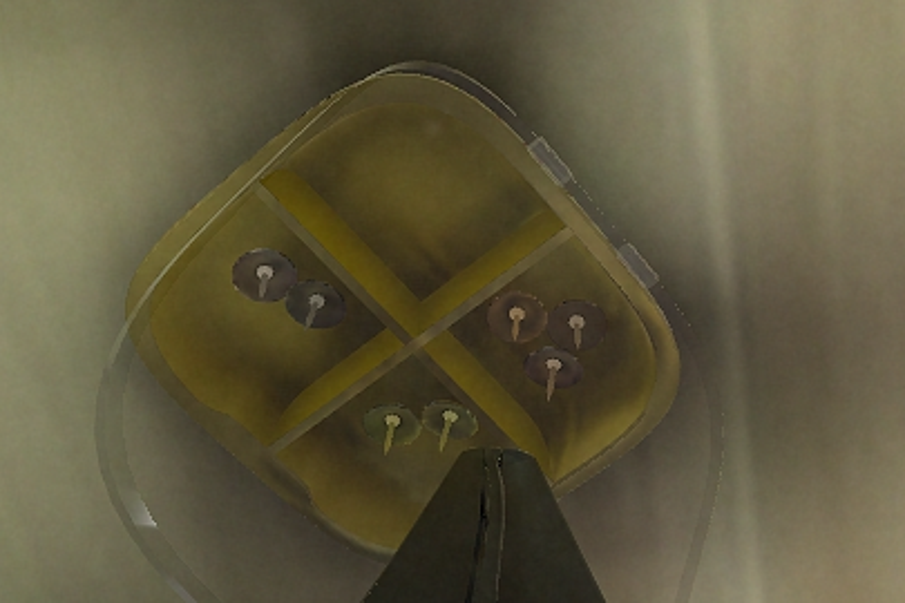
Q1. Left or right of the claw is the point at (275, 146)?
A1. Left.

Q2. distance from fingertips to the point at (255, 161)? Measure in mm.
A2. Around 62mm.

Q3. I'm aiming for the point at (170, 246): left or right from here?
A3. Left.

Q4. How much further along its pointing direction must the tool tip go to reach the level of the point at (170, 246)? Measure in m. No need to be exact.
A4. Around 0.05m.

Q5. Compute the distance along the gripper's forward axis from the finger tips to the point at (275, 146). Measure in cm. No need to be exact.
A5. Around 5cm.

